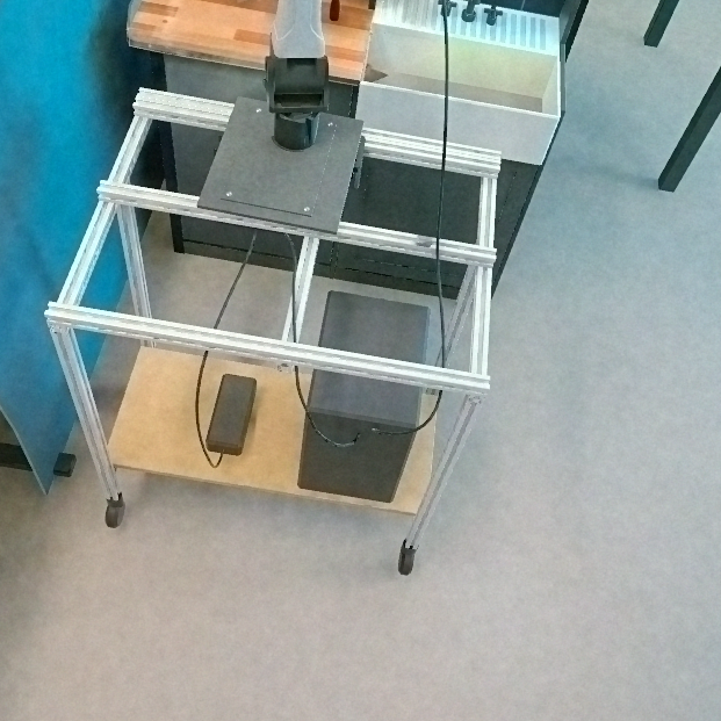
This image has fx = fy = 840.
Which lies at a shorter distance from the camera: the spot at pixel column 701, row 28 or the spot at pixel column 689, row 223?
Answer: The spot at pixel column 689, row 223 is in front.
Which lies at a shorter distance from the camera: the spot at pixel column 604, row 404 or the spot at pixel column 683, row 26?
Answer: The spot at pixel column 604, row 404 is in front.
Which lies at a shorter distance from the camera: the spot at pixel column 570, row 692 or the spot at pixel column 143, row 57?
Answer: The spot at pixel column 570, row 692 is in front.
Can you estimate how far the spot at pixel column 701, row 28 is from the spot at pixel column 689, row 223, in meters?
Answer: It comes to 0.85 meters.
Camera-to-spot at pixel column 538, row 230 range, in meters?
Answer: 2.01 meters.
